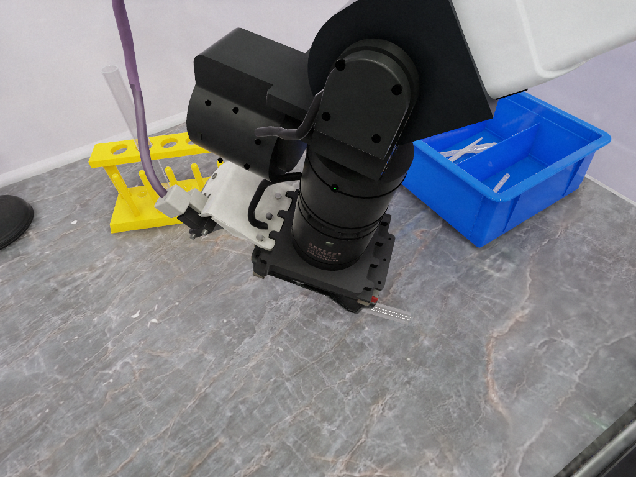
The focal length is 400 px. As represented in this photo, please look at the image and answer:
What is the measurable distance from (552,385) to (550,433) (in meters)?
0.045

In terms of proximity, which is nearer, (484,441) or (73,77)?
(484,441)

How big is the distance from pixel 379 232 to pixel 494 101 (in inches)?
6.98

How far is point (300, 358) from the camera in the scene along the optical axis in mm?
411

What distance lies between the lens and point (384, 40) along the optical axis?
14.0 centimetres

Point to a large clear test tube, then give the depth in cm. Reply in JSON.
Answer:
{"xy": [113, 71], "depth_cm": 43.2}

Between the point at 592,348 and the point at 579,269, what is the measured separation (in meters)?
0.100

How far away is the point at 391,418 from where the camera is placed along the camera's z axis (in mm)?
367

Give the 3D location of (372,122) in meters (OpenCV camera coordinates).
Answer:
(0.020, -0.044, 0.151)

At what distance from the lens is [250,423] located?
371 millimetres

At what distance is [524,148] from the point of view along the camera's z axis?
0.569 metres

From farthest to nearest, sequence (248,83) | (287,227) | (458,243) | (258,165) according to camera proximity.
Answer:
1. (458,243)
2. (287,227)
3. (258,165)
4. (248,83)

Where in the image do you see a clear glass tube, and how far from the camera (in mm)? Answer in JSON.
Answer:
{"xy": [387, 313], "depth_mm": 374}

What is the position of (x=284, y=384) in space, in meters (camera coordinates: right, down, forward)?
(-0.033, 0.143, 0.393)

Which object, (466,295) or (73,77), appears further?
(73,77)

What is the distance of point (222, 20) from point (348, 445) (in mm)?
671

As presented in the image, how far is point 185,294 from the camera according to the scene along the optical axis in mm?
472

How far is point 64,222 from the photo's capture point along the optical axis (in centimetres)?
56.4

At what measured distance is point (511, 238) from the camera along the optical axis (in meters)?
0.497
